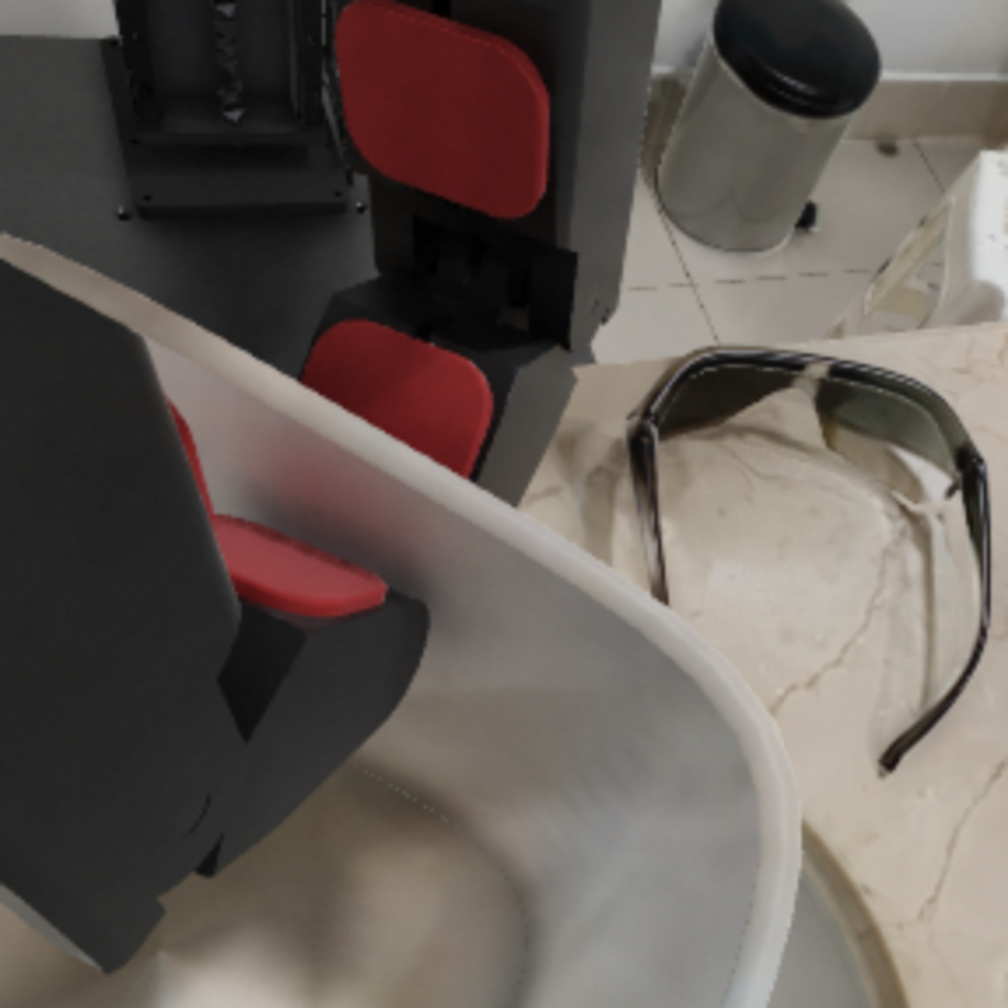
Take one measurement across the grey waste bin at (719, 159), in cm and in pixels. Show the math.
True size ≈ 22.8 cm
Edges: (689, 90), (836, 146)
Apparent size = sqrt((836 - 689)^2 + (146 - 90)^2) = 157 px
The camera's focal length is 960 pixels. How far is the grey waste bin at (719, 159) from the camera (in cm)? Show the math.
Distance = focal length * true size / apparent size = 960 * 22.8 / 157 = 139.4 cm
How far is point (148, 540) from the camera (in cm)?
8.7
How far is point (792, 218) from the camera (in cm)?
152.5
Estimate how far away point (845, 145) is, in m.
1.752
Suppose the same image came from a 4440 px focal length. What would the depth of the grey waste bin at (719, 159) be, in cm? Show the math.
Distance = focal length * true size / apparent size = 4440 * 22.8 / 157 = 644.8 cm
